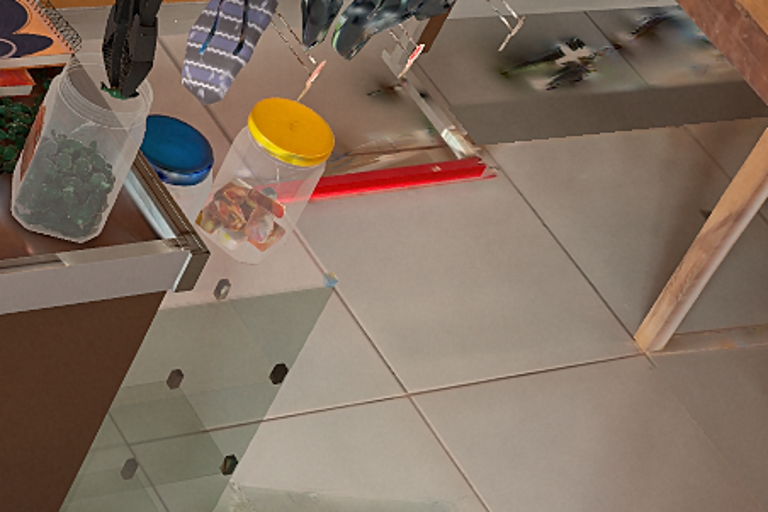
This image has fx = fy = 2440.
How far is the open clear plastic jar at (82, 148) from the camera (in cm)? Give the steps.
True size ~ 12.8 cm
Opposite edges: (32, 126), (129, 169)
Size in pixels = sqrt((129 - 32)**2 + (169 - 126)**2) = 106 px
Distance from the camera = focal length * true size / size in pixels = 2440 * 12.8 / 106 = 294.6 cm
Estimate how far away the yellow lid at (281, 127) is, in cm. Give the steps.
True size ~ 11.9 cm
Opposite edges: (251, 112), (331, 152)
Size in pixels = sqrt((331 - 251)**2 + (152 - 112)**2) = 89 px
Distance from the camera = focal length * true size / size in pixels = 2440 * 11.9 / 89 = 326.2 cm
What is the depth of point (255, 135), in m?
3.223
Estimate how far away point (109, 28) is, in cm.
276.8
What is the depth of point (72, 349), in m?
2.932
